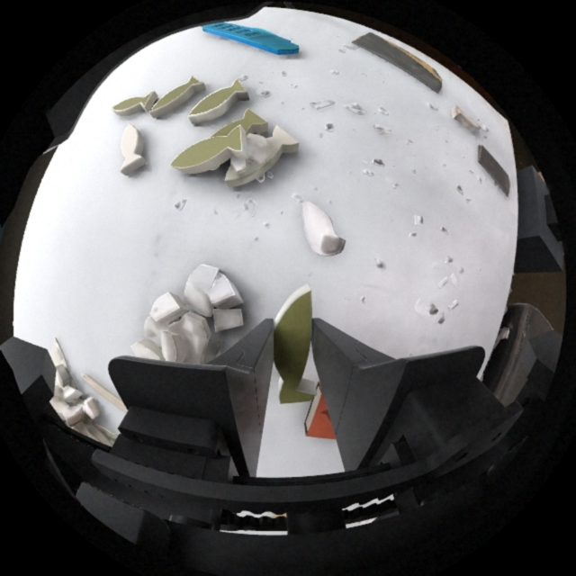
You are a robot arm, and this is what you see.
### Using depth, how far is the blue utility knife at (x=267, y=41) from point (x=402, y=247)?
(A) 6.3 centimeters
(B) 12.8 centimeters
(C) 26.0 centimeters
(C) 26.0 centimeters

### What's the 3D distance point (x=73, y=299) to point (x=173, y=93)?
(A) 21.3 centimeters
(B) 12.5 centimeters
(A) 21.3 centimeters

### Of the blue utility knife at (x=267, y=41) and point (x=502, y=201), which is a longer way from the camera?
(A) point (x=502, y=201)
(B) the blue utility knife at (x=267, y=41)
(A) point (x=502, y=201)

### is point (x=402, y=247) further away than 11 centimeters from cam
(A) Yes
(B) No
(A) Yes

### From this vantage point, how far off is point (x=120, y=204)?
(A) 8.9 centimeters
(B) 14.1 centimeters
(B) 14.1 centimeters

